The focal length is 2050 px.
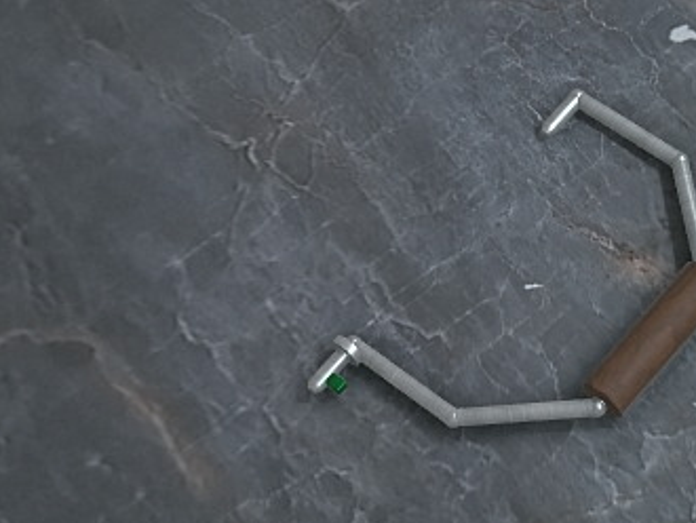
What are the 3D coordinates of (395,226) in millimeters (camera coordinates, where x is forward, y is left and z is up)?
(732, -17, 12)

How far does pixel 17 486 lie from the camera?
711 mm

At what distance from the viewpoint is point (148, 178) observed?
75.7cm

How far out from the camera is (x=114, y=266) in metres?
0.74

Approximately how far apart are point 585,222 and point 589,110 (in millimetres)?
43

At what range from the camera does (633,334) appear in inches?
26.92

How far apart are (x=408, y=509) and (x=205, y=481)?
0.234 feet

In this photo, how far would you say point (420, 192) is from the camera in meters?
0.74

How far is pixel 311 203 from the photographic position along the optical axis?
0.74 m

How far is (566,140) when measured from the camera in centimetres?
73.7

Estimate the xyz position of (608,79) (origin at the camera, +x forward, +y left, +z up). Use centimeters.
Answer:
(74.6, -9.5, 6.6)

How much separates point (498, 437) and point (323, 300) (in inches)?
3.23

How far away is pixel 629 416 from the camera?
0.69 metres

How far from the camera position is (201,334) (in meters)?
0.72

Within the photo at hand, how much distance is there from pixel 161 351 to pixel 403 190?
0.10 metres

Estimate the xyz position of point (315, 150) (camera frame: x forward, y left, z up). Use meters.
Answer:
(0.751, 0.012, 0.041)
